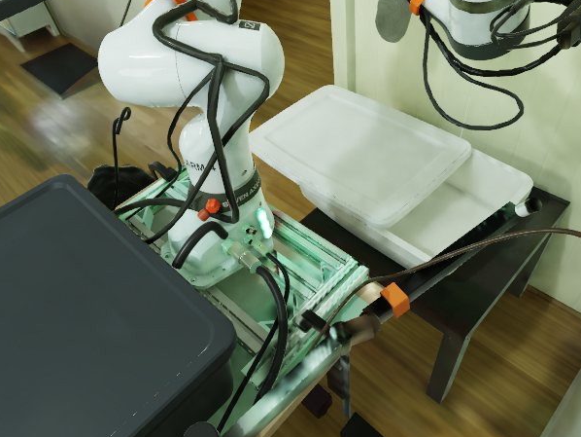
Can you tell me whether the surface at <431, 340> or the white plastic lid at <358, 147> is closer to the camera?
The white plastic lid at <358, 147>
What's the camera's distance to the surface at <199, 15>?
About 62.5 cm
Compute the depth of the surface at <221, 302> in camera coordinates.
About 74.0 cm
